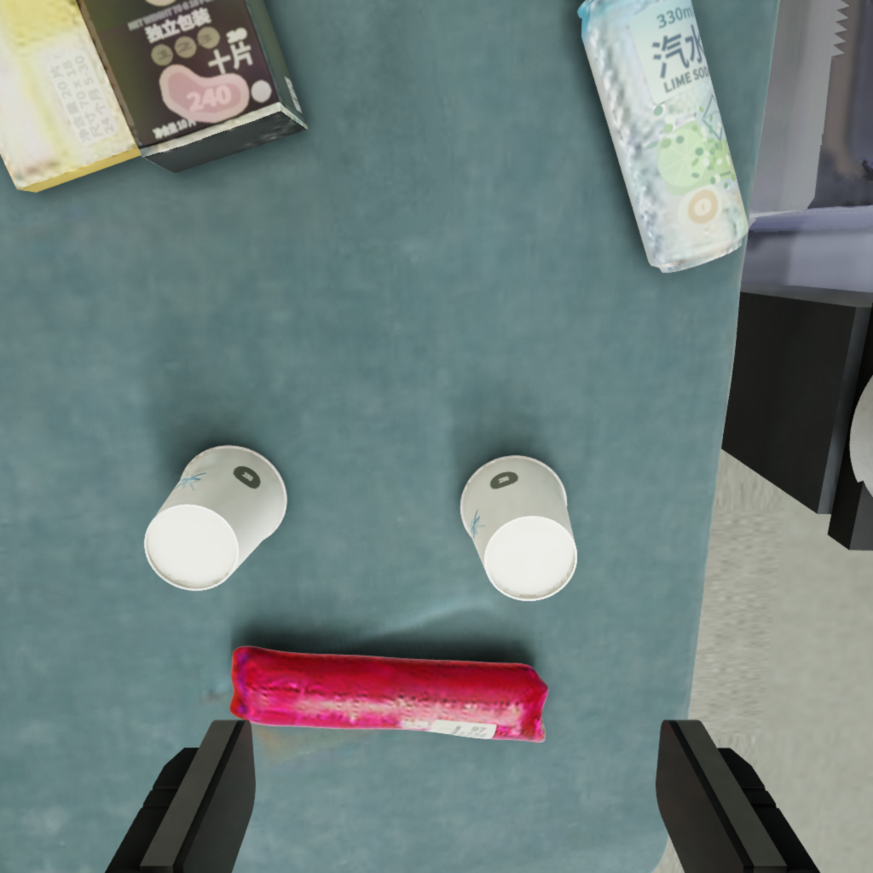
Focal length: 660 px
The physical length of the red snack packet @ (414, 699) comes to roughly 8.3 in.
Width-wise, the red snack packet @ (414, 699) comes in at 1.9 in.
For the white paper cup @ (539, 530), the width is 2.4 in.
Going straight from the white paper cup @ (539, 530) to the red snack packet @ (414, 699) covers 6.2 in.
